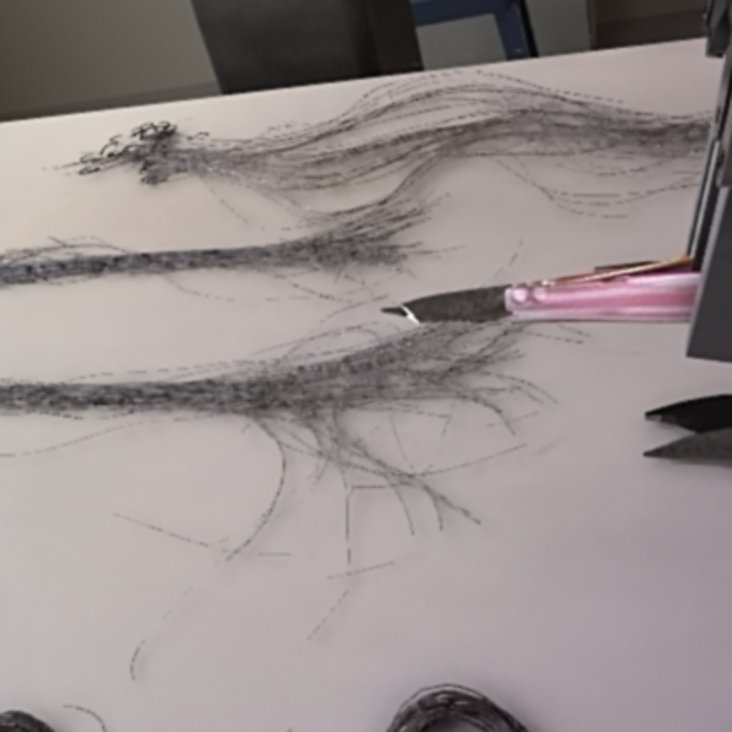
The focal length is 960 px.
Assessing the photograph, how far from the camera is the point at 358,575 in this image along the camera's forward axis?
1.029ft

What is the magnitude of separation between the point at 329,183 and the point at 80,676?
314mm

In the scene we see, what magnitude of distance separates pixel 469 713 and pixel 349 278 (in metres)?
0.240

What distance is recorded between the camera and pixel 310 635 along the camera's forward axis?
0.300 meters

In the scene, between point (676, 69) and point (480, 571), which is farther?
point (676, 69)

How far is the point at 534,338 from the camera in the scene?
0.389 metres

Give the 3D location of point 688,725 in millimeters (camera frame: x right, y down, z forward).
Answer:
(83, 92, 246)

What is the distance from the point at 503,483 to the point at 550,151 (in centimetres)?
24.3

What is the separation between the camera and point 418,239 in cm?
47.5

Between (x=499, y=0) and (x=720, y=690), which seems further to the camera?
(x=499, y=0)

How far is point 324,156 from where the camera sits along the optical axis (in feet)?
1.878

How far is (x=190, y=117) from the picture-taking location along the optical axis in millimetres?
690

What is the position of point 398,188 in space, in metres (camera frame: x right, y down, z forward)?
(0.018, -0.096, 0.516)

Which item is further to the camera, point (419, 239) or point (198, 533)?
point (419, 239)

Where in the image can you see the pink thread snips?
(577, 296)

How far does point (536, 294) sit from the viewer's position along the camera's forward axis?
0.250 meters

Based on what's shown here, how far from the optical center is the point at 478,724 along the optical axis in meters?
0.257

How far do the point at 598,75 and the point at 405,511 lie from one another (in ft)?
1.204
